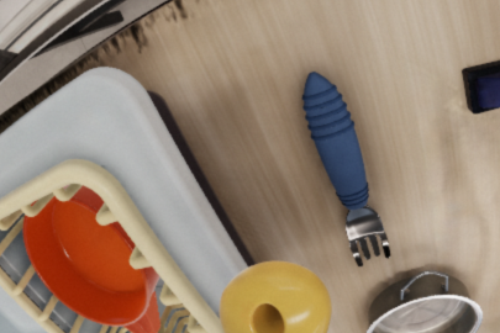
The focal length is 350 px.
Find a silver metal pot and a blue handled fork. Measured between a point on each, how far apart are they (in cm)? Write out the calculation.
Silver metal pot: at (420, 329), depth ≈ 31.0 cm
Blue handled fork: at (350, 170), depth ≈ 19.1 cm
Difference across the image ≈ 16.4 cm
Depth difference = 31.0 − 19.1 = 11.9 cm
Total distance = √(difference across the image² + depth difference²) = √(16.4² + 11.9²) = 20.3 cm
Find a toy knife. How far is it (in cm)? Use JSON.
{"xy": [288, 323], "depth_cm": 6.9}
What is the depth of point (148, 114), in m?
0.111
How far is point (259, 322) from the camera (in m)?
0.075
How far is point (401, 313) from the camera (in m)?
0.294
